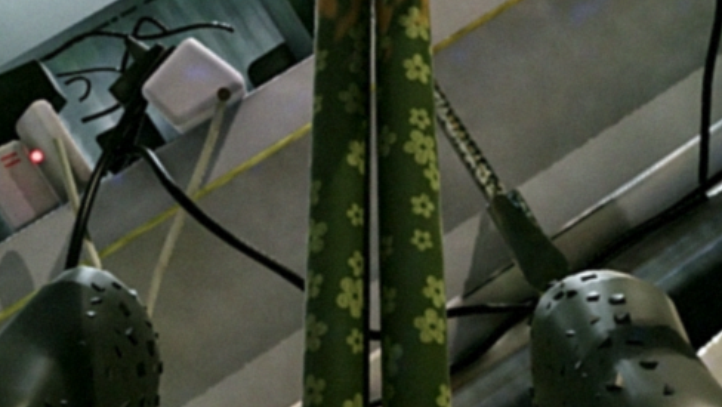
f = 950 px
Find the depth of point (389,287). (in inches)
4in
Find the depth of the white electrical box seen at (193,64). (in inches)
25in
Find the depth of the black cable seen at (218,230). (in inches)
24in
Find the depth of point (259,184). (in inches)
28in
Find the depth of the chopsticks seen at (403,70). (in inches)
5in
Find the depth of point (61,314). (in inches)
3in
